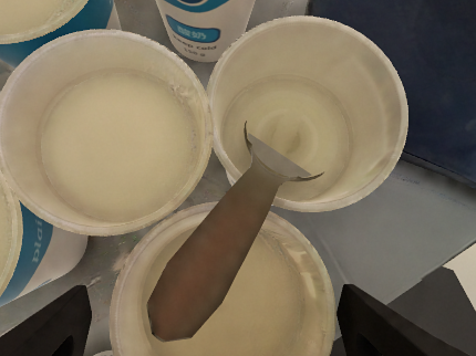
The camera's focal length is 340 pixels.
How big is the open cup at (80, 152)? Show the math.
Real size ≈ 7.0 cm
Edge pixels: (26, 207), (178, 56)
Size in pixels = √((178 − 26)² + (207 − 56)²) = 214 px
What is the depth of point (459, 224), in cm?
20.4
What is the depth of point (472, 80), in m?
0.182
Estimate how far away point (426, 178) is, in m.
0.207
